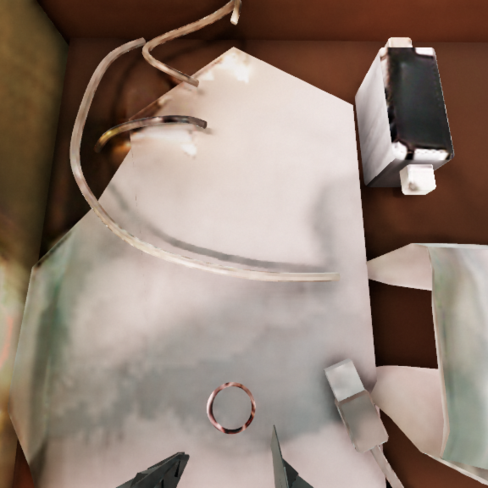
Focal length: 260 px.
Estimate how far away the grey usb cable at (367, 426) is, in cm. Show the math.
True span ≈ 1.4 cm
Edges: (348, 435), (381, 420)
Span in the image = √((381 − 348)² + (435 − 420)²) = 36 px
Distance from the camera = focal length × true span ÷ span in the image = 260 × 1.4 ÷ 36 = 10.1 cm
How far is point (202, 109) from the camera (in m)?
0.14
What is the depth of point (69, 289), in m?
0.12
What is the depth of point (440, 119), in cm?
11.7
